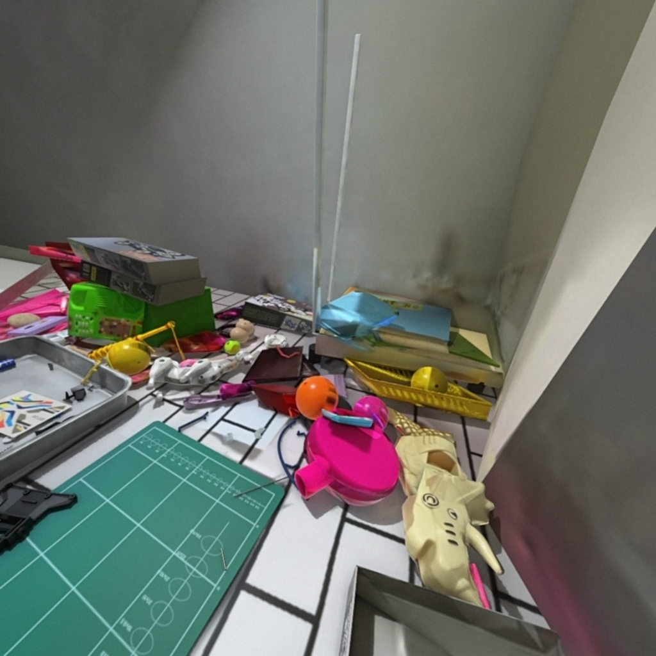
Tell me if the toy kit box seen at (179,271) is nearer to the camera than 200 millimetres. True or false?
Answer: false
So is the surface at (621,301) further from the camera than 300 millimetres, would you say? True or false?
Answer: false
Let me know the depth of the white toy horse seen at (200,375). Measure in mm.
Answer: about 416 millimetres
